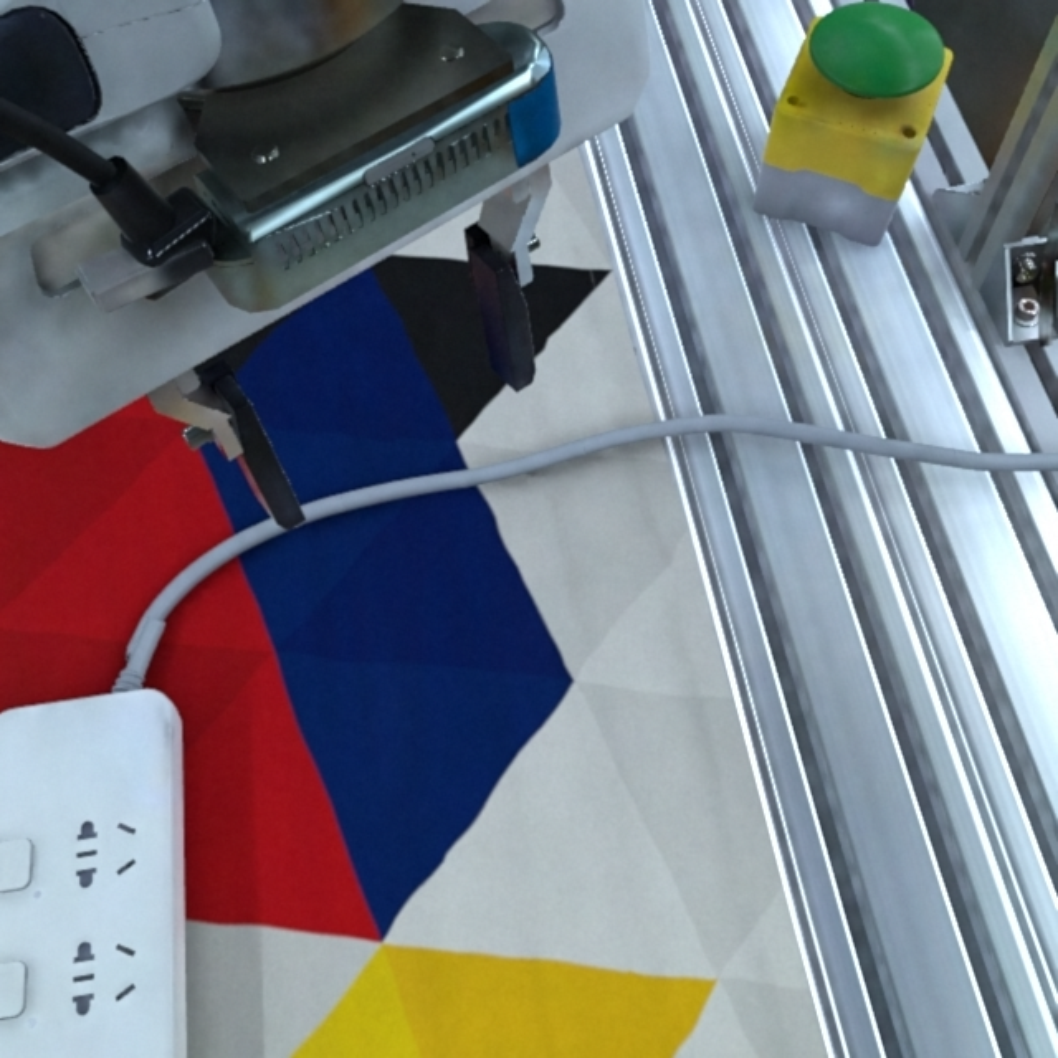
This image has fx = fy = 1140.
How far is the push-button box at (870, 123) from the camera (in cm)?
52.1
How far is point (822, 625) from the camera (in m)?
0.478
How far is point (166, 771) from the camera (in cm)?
42.1
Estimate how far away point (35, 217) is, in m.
0.229
